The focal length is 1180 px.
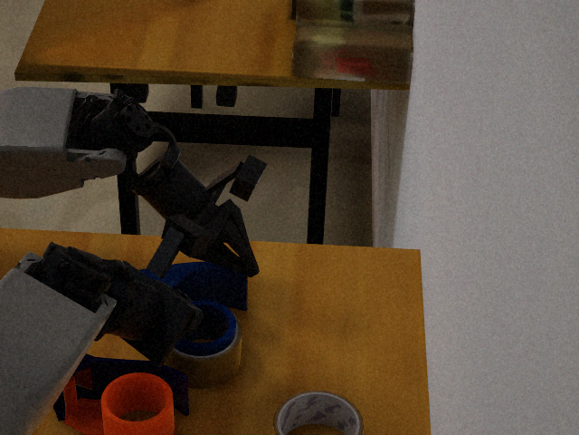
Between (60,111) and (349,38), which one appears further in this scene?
(349,38)

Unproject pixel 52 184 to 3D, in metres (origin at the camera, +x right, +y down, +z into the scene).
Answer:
(-0.254, -0.035, 1.268)

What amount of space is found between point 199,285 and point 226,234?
0.106 meters

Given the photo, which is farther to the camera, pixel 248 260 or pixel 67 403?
pixel 248 260

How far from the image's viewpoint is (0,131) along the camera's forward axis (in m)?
1.239

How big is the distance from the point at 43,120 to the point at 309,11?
0.626 metres

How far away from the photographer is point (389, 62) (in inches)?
68.34

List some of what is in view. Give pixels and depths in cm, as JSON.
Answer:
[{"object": "cardboard box", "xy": [309, 53], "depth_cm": 173.9}, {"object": "tape roll", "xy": [342, 409], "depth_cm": 120.9}]

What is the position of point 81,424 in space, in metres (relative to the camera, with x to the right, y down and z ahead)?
(-0.215, 0.214, 1.223)

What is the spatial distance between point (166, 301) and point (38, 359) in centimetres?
23.8

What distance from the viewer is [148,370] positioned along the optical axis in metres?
1.230

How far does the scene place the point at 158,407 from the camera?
4.045ft

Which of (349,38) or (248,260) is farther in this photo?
(349,38)

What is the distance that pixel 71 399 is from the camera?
121.8cm

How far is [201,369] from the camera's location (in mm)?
1249

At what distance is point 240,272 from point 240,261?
1.3 cm

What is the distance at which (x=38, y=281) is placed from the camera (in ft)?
3.340

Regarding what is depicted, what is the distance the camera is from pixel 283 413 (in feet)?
3.921
